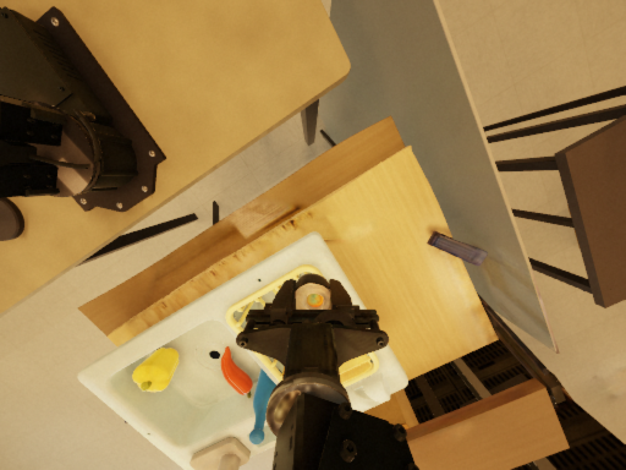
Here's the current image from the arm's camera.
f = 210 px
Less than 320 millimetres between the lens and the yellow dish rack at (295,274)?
yep
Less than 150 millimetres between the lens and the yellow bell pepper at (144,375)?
nope
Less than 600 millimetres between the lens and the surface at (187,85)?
yep
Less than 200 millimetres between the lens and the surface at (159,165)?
nope
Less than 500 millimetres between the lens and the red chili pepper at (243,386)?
yep
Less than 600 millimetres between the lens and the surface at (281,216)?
yep
